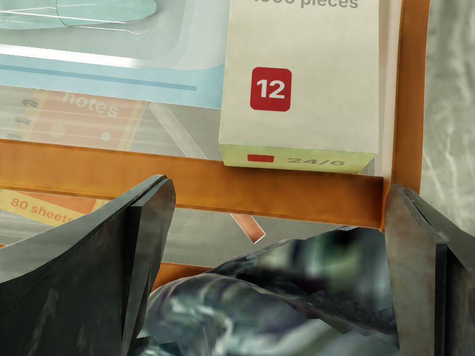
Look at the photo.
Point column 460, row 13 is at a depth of 382 mm.
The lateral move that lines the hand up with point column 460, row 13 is 125 mm to the right.
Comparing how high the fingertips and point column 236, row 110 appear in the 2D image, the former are lower.
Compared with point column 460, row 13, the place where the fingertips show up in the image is lower.
